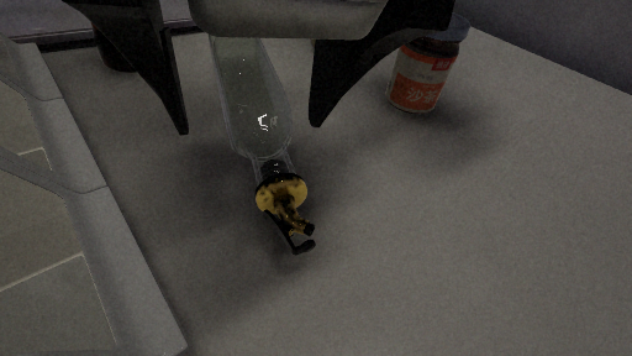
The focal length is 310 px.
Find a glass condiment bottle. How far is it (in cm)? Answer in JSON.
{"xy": [236, 59], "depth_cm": 28.7}
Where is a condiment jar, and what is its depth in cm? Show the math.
Position in the image: (416, 64)
Opposite edges: (409, 113), (432, 38)
Span in the image = √((432 − 409)² + (113 − 38)²) = 78 px
Physical span ≈ 8.3 cm
Depth = focal length × physical span ÷ span in the image = 310 × 8.3 ÷ 78 = 33.0 cm
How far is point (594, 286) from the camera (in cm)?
22.4
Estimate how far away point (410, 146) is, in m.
0.317
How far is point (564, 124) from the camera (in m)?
0.386
